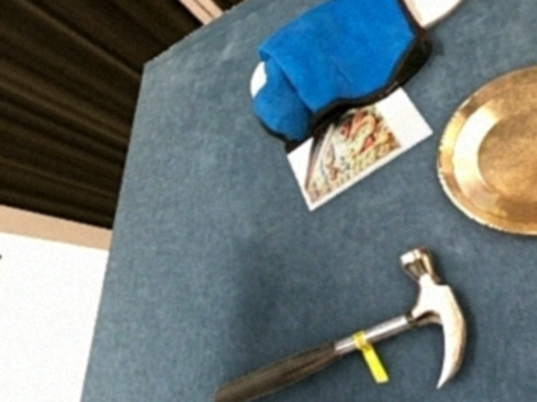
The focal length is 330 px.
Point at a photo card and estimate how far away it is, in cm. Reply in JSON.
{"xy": [347, 148], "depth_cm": 34.9}
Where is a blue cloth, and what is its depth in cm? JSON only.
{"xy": [359, 61], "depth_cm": 33.2}
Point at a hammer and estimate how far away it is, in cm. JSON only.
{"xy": [248, 387], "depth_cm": 31.0}
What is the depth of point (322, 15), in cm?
35.7
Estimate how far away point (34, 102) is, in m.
0.650
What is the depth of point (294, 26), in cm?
37.1
